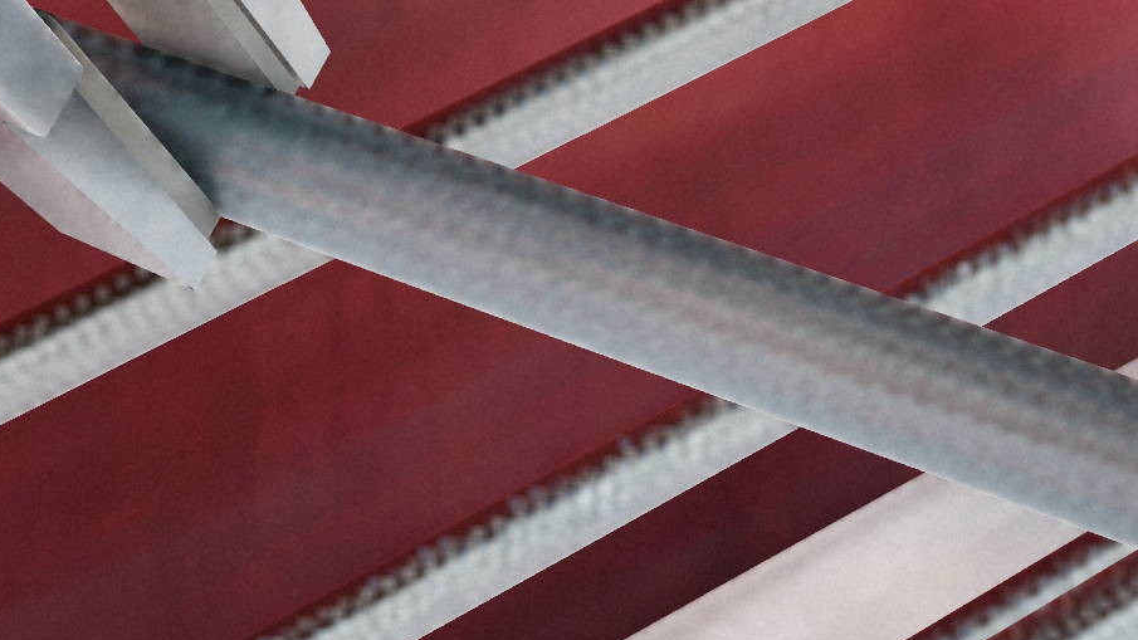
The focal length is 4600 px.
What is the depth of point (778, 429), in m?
0.708
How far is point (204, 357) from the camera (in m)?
0.877
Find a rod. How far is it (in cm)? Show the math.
Pixel: (921, 400)
Endpoints: (572, 343), (622, 205)
Span in the image = √((622 − 572)² + (343 − 205)²) = 147 px
Real span ≈ 1.2 cm
Distance = focal length × real span / span in the image = 4600 × 1.2 / 147 = 37.6 cm
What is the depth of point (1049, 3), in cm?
98.4
